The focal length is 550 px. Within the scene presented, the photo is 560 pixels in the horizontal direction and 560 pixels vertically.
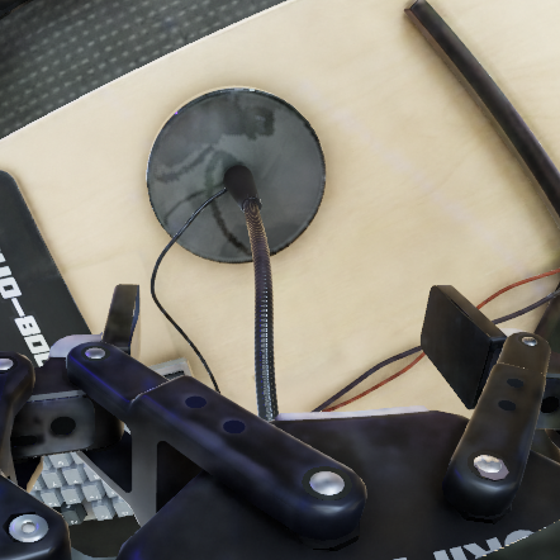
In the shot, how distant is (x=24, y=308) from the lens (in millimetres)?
380

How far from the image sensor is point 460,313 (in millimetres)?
148

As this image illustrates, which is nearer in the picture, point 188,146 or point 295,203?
point 188,146

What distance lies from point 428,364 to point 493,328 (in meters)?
0.345

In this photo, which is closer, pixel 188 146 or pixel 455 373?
pixel 455 373

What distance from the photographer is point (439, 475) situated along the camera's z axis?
3.37 inches

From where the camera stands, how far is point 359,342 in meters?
0.447

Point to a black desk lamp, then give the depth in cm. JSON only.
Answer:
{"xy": [275, 133], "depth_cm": 34.7}

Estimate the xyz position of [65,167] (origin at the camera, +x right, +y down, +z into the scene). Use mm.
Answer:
(-145, -76, 351)

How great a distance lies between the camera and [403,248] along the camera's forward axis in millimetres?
421

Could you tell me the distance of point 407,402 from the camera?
0.483 m

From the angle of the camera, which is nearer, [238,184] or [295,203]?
[238,184]

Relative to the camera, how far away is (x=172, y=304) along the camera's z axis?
405 mm

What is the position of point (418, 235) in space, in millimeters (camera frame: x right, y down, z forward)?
(108, -33, 419)

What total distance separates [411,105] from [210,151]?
0.150 metres

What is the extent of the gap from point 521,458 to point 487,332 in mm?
60

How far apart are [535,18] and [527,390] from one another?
38.1cm

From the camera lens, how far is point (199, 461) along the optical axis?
8.2 cm
